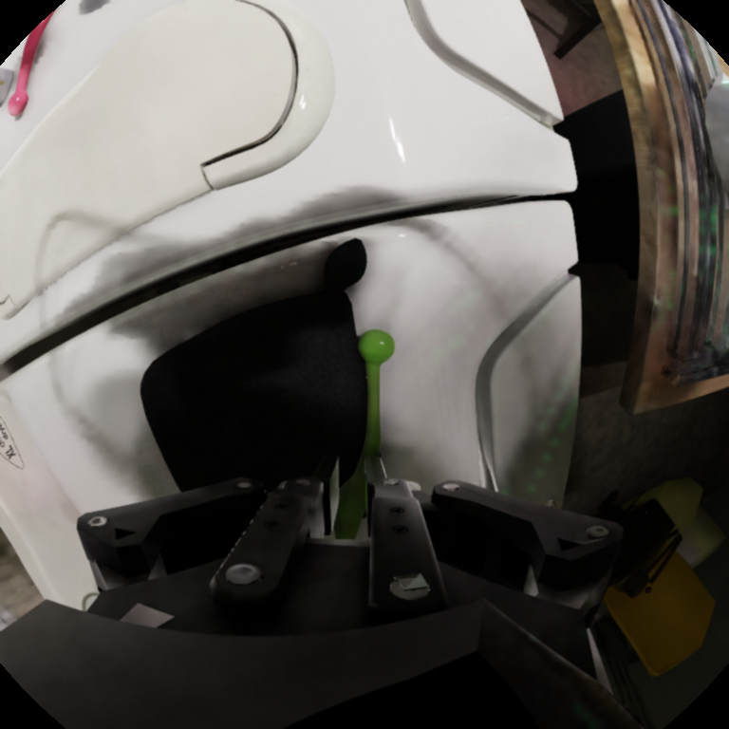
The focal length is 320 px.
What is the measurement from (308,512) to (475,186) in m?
0.157

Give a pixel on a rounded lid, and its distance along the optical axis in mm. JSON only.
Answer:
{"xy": [196, 69], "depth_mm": 92}

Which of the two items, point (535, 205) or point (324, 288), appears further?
point (535, 205)

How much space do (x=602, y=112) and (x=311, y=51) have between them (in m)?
0.368

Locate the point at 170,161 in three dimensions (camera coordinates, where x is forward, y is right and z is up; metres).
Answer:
(0.113, -0.091, 0.095)

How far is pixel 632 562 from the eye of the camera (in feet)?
3.503

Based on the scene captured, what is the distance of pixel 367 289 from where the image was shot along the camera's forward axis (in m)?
0.151

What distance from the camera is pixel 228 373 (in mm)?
159

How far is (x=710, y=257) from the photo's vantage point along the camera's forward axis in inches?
6.81

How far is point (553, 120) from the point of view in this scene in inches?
6.61

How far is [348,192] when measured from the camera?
0.129 metres

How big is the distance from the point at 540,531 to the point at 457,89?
18.7 centimetres

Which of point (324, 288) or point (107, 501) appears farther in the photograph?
point (107, 501)

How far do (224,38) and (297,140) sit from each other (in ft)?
0.238

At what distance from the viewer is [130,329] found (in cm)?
16.2

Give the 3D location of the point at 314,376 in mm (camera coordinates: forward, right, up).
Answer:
(161, -25, -6)

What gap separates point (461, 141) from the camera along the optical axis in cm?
12.7

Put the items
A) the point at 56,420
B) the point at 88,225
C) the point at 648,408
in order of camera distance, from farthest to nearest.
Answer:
the point at 648,408 → the point at 56,420 → the point at 88,225
